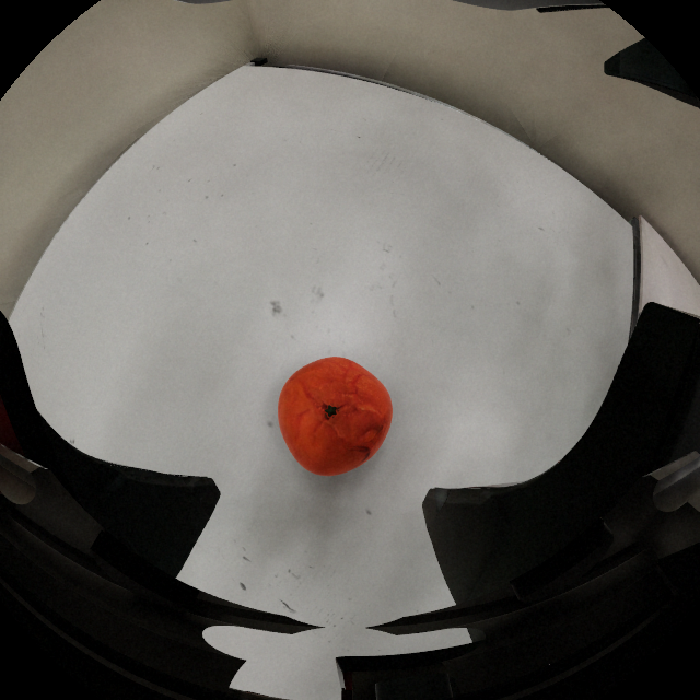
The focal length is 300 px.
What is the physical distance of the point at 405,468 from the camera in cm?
19.5

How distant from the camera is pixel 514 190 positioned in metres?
0.258

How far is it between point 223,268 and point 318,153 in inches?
6.38

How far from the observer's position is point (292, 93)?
1.004 ft

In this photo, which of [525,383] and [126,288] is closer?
[525,383]

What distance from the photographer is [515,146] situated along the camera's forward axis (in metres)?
0.281

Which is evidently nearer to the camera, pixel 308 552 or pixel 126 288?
pixel 308 552

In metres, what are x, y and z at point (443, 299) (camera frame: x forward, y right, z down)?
(0.225, 0.074, -0.040)

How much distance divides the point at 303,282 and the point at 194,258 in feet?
0.362

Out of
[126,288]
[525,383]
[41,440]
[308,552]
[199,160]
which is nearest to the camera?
[41,440]

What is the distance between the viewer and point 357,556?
0.179 m

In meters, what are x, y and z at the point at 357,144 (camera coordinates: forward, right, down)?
(0.271, 0.008, -0.225)

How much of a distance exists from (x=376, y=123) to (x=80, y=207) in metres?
0.431

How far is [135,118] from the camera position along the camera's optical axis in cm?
27.6

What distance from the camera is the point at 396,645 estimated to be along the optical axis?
6.12 inches

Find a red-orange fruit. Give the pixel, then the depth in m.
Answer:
(321, 427), 0.136 m

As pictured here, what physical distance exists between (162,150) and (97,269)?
191 mm

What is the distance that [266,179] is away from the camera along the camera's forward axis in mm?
258
